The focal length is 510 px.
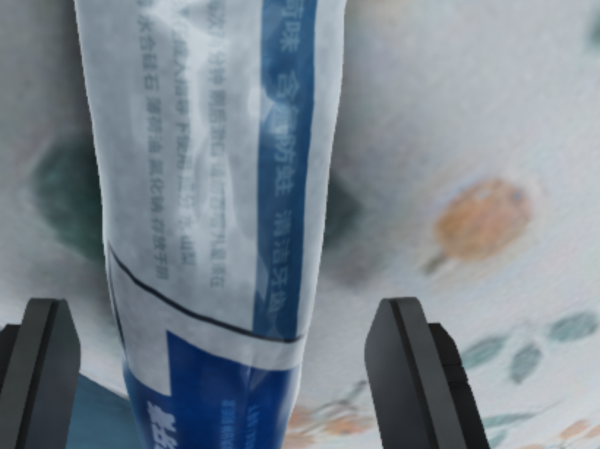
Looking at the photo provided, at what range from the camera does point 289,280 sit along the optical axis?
0.081 metres

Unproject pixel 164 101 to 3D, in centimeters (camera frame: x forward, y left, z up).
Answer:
(6.4, 1.8, 1.6)

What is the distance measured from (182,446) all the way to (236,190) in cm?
6.1

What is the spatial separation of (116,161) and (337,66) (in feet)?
0.113

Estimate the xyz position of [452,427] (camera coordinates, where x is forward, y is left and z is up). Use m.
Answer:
(0.079, -0.027, -0.034)

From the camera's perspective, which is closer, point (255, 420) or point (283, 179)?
point (283, 179)

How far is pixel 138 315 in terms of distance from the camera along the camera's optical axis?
0.266 ft

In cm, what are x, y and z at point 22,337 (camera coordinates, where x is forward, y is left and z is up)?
(8.1, 5.0, -2.1)

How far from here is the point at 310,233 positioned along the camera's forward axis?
3.20 inches

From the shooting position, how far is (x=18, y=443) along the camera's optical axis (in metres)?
0.066

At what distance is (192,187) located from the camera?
70 millimetres

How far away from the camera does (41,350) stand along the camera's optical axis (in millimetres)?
80

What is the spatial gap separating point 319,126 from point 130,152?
27 millimetres

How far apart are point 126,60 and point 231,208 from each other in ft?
0.083

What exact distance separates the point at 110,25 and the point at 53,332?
0.057 m

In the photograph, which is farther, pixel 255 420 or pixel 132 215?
pixel 255 420

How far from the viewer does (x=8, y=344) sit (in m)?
0.083

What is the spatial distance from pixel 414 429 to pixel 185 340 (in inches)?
1.70

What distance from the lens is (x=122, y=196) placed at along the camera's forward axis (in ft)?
0.233

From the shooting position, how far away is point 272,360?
8.9 cm
